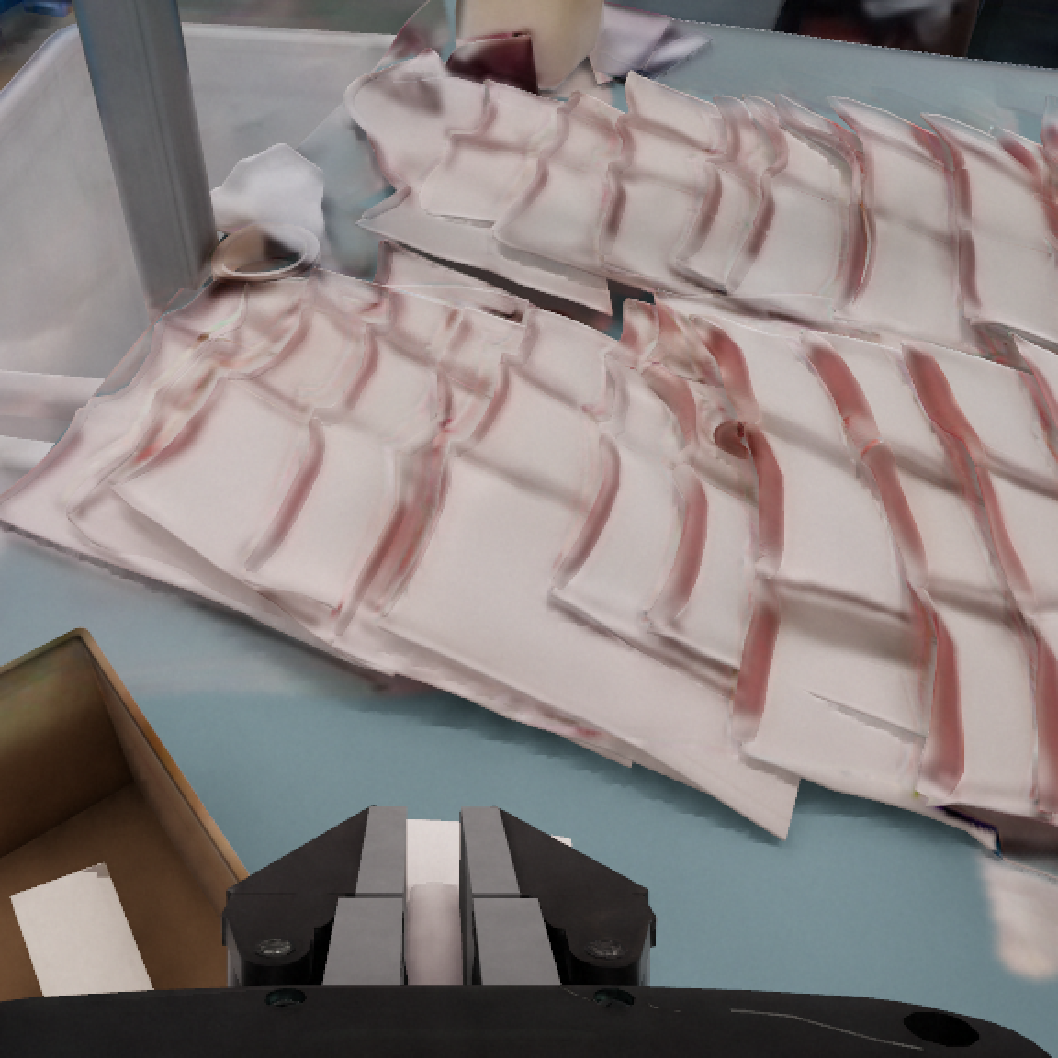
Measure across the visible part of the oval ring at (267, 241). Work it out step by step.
Real size ≈ 7.9 cm
Opposite edges: (211, 258), (319, 248)
Size in pixels = √((319 − 211)² + (258 − 248)²) = 108 px
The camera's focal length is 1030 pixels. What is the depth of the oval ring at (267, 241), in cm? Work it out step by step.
Depth = focal length × real size ÷ size in pixels = 1030 × 7.9 ÷ 108 = 75.3 cm
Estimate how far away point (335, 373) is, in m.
0.622
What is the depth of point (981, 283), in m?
0.679
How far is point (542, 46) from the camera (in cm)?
94.6
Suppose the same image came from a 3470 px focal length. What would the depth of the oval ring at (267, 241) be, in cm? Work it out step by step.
Depth = focal length × real size ÷ size in pixels = 3470 × 7.9 ÷ 108 = 253.8 cm
